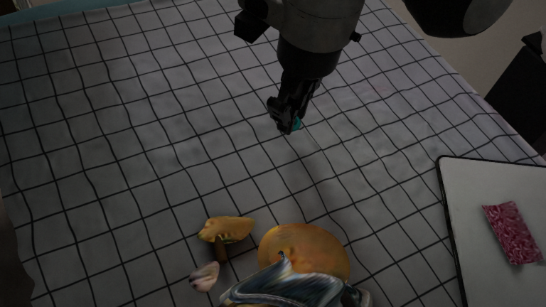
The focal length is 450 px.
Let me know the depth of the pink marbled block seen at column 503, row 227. About 60.8 cm.
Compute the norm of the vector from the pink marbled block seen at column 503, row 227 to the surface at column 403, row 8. About 155.5 cm.
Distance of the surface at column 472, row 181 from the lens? About 64.7 cm.
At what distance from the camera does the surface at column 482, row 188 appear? About 64.2 cm.
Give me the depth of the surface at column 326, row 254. About 48.0 cm.
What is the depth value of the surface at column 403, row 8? About 195.4 cm.
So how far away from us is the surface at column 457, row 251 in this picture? About 57.9 cm.
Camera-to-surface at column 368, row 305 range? About 51.3 cm.
